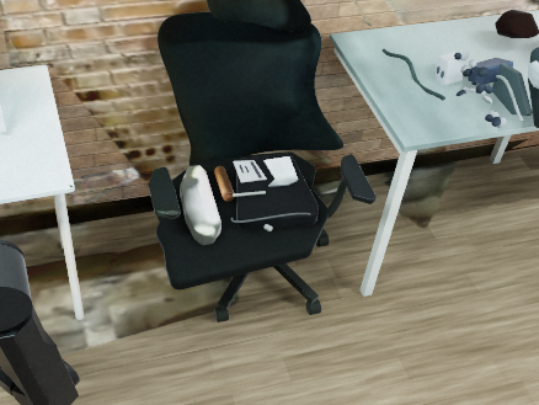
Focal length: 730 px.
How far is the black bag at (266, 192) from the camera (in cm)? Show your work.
Real span ≈ 25.4 cm
Endpoints: (234, 196), (309, 188)
Apparent span = √((309 − 234)² + (196 − 188)²) = 75 px
Distance = focal length × real span ÷ apparent span = 730 × 25.4 ÷ 75 = 247.2 cm
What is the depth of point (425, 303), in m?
2.75
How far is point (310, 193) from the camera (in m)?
2.38
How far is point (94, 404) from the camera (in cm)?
238.7
